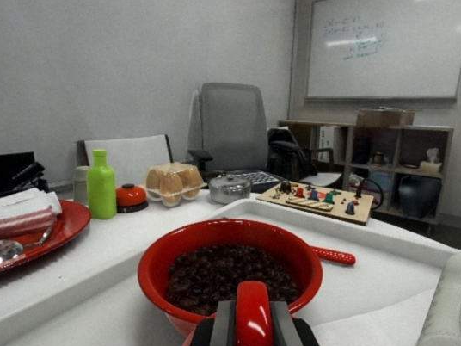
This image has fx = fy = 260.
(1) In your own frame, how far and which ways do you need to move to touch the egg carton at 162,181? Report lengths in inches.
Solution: 6.3 inches to the left, 2.5 inches up, 15.6 inches forward
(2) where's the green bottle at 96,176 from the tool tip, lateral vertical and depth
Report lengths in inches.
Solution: 9.8 inches to the left, 2.7 inches up, 13.0 inches forward
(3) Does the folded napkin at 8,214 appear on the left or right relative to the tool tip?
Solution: left
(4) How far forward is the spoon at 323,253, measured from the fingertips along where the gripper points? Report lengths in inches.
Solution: 9.3 inches
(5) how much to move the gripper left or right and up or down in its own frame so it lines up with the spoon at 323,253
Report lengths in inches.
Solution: 3.9 inches to the right, 1.3 inches down
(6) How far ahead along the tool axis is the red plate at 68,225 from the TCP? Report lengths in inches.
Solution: 11.5 inches
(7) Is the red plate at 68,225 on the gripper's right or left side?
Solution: left
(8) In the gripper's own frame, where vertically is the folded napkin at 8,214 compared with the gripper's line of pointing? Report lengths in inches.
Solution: 0.5 inches up
